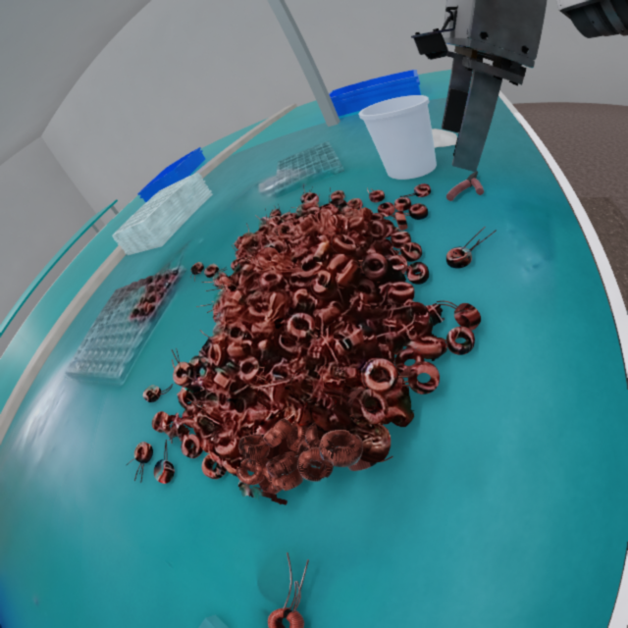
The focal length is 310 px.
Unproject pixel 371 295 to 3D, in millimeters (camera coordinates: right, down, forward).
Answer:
(58, -18, 306)

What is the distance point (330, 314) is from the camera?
0.28 metres

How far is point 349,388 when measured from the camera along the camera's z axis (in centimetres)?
25.0

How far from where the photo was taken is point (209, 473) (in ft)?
0.85

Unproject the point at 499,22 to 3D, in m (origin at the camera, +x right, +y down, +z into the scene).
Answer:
(0.106, -0.166, 0.095)

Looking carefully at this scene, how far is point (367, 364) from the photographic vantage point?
24.7 cm

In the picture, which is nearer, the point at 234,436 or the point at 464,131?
the point at 464,131

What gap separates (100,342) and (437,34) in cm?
74.6

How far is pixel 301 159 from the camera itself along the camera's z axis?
79.2cm

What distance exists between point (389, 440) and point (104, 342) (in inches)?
23.91

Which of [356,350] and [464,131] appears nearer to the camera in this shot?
[464,131]

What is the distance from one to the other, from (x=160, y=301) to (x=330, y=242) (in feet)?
1.24

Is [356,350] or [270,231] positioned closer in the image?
[356,350]

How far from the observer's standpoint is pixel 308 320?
27.8 centimetres

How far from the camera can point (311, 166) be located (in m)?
0.72

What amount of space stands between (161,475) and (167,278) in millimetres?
428

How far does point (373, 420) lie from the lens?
0.673 ft
